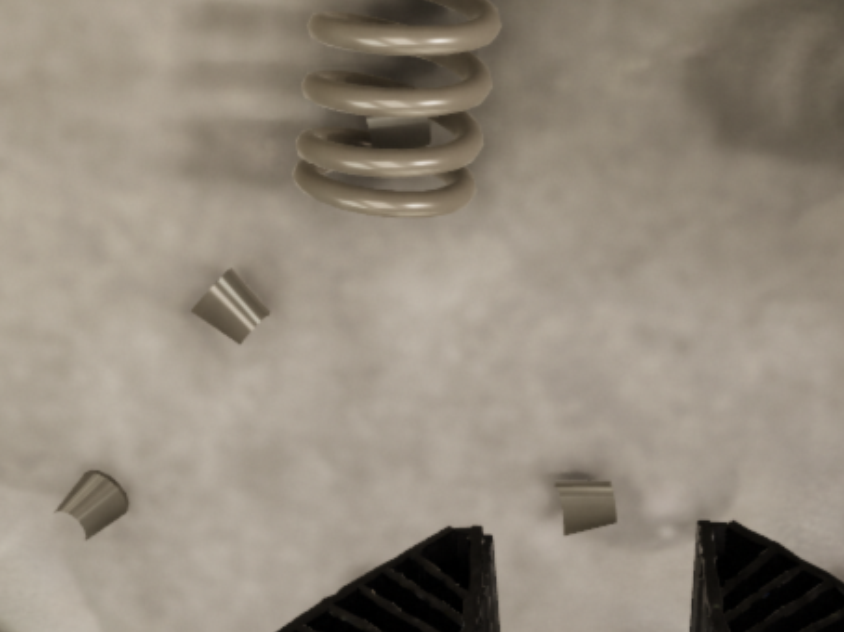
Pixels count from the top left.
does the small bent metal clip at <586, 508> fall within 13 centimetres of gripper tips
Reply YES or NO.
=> YES
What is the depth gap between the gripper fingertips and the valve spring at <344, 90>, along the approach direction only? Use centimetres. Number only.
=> 5.9
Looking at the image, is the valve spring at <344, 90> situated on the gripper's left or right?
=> left
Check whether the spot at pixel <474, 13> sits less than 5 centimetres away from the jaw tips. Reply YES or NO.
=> NO
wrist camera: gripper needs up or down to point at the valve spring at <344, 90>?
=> up
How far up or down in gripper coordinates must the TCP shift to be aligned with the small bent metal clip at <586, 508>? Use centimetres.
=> 2.9 down
